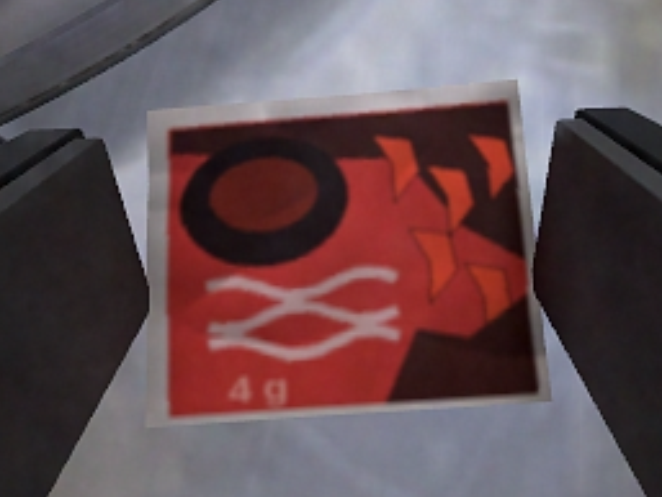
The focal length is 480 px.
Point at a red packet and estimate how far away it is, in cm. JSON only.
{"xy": [287, 310], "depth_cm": 7.1}
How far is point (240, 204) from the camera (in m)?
0.074
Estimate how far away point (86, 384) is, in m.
0.055
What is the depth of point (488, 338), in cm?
7.2
